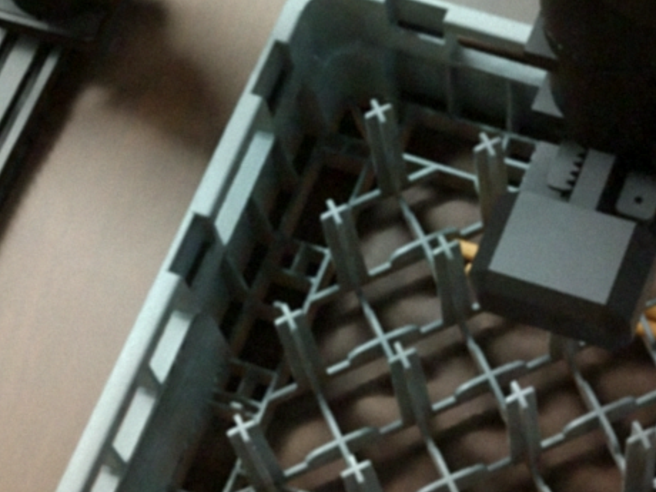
how far pixel (447,468) from the grey dishwasher rack near (401,40)
Use a full sentence. The distance of pixel (447,468) from the grey dishwasher rack near (401,40) is about 20.2 centimeters.
I want to know how far the grey dishwasher rack near (401,40) is from the camera. Use a full sentence. The distance between the lens and the grey dishwasher rack near (401,40) is 90.6 centimeters.
Would you say pixel (223,311) lies more than 200 centimeters from where the camera is? (yes/no) No.
Pixel (156,86): more than 67 centimeters from the lens or not? (yes/no) Yes.
Can you tell how far pixel (447,468) is from the camera? Use a full sentence. From where the picture was taken, pixel (447,468) is about 86.0 centimeters away.
